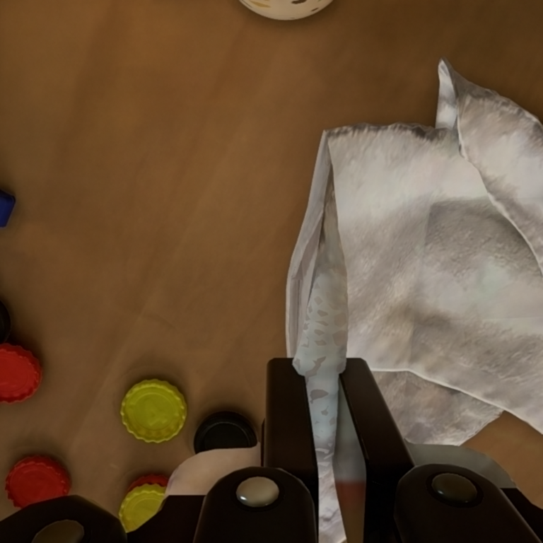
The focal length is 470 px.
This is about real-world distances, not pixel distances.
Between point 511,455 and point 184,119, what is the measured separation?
0.23m

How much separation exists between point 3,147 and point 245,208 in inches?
4.38

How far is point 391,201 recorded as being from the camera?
0.556 feet

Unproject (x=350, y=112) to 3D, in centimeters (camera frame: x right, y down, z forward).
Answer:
(3.4, -6.9, 20.5)

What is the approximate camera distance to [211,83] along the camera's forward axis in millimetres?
204

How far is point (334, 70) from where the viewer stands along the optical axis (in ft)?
0.66

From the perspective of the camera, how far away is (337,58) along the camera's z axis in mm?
201

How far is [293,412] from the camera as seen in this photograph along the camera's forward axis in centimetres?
7.1

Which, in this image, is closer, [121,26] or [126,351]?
[121,26]

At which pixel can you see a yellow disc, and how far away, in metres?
[150, 416], 0.232 metres

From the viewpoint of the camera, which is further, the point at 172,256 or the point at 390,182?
the point at 172,256

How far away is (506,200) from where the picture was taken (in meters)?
0.20

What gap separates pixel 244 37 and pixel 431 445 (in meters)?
0.18

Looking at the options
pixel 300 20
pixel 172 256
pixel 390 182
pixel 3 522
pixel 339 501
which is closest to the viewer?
pixel 3 522

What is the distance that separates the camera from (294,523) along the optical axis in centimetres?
4.6

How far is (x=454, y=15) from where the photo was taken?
7.74 inches

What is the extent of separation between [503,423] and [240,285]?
0.484ft

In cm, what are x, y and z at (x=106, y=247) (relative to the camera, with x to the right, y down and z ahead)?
(-7.7, -1.1, 21.9)
